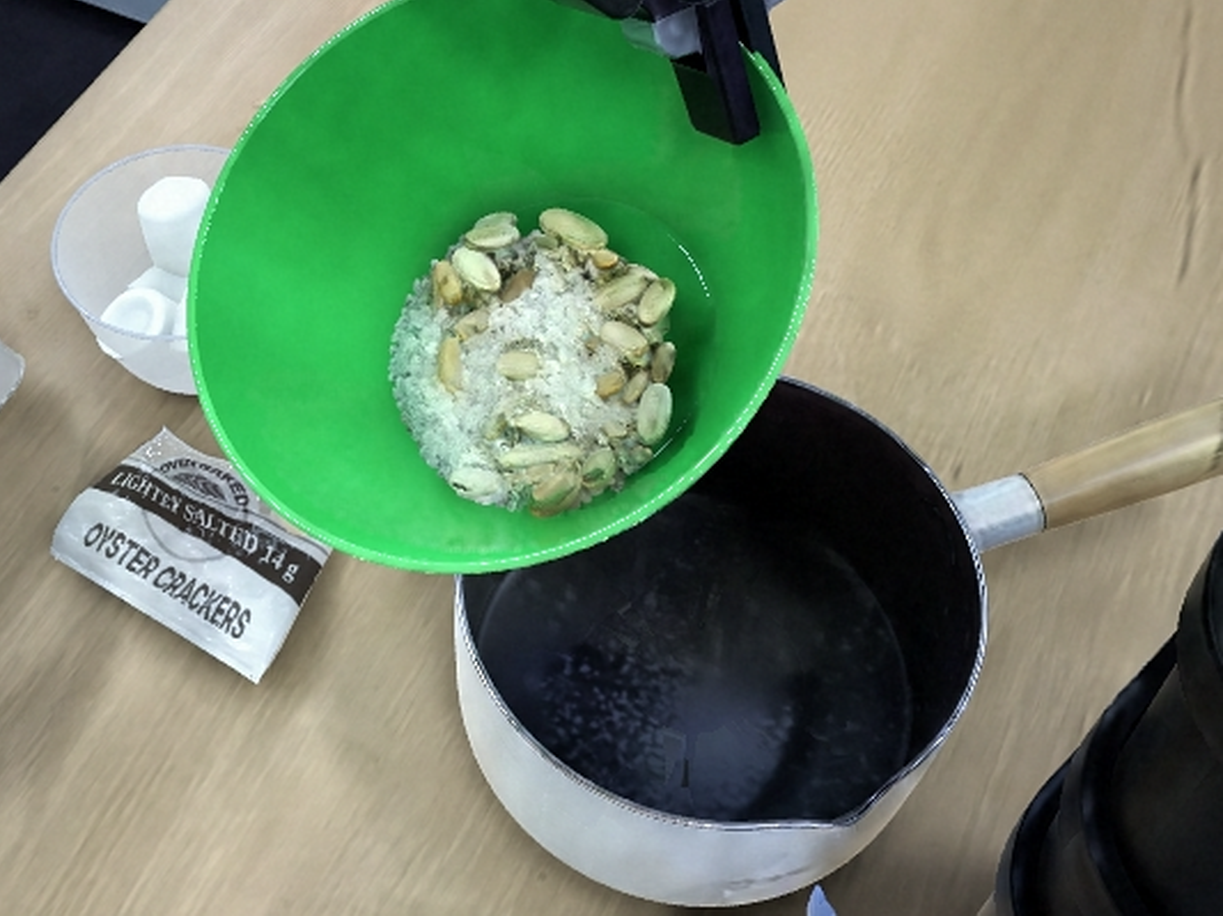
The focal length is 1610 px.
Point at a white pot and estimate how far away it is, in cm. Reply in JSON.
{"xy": [659, 731], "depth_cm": 55.1}
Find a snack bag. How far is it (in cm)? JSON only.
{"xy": [147, 554], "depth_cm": 57.5}
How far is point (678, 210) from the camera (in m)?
0.433
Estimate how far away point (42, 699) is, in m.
0.559
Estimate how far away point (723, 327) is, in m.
0.422
